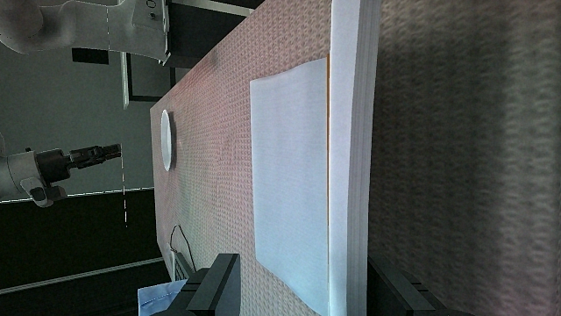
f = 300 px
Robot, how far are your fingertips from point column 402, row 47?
143 mm, roughly.
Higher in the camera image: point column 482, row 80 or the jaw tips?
Point column 482, row 80 is higher in the camera image.
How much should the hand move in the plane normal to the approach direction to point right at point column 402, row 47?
Aligning the claw with point column 402, row 47 in the gripper's own frame takes 63 mm to the right and 101 mm up.
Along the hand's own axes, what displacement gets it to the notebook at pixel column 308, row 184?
The move is 17 mm to the right, 11 mm up and 156 mm forward.
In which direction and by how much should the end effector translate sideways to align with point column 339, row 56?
14 mm to the right, more or less.
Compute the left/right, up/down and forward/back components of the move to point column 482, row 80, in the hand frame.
Move the gripper 85 mm to the right, 76 mm up and 41 mm forward.
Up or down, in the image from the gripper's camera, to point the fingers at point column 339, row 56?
Camera frame says up.
